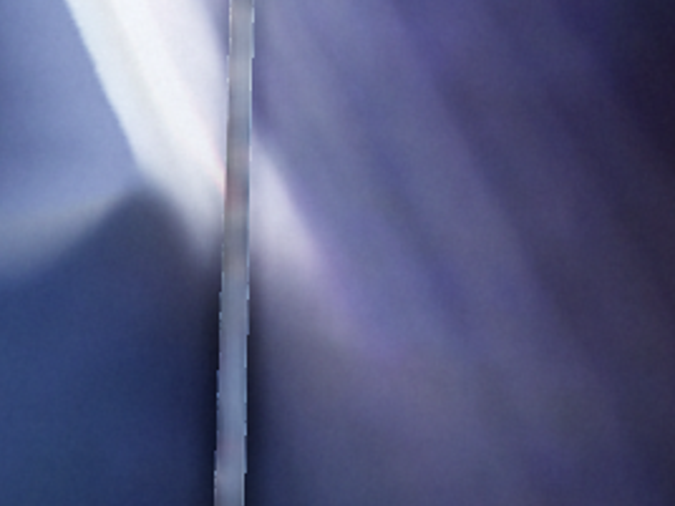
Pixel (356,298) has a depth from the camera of 23.2 cm.
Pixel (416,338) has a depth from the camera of 23.4 cm.
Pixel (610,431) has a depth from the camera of 23.1 cm.
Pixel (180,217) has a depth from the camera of 22.3 cm.
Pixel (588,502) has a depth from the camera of 22.4 cm.
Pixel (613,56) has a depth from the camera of 27.3 cm.
